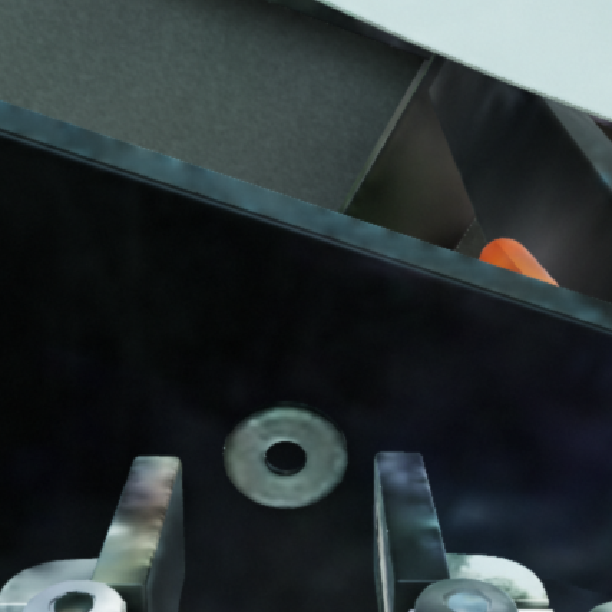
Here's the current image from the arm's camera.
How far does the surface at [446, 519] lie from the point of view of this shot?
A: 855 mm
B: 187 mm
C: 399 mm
B
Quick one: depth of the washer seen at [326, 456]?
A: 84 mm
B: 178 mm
B
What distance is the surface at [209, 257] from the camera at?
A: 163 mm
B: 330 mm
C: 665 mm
A
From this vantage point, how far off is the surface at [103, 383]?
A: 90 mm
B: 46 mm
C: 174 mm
C
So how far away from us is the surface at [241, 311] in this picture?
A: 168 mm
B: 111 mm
A
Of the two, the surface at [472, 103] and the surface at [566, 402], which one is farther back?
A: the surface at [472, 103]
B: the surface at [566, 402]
A
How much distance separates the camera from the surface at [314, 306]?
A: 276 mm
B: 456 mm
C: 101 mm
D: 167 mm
D
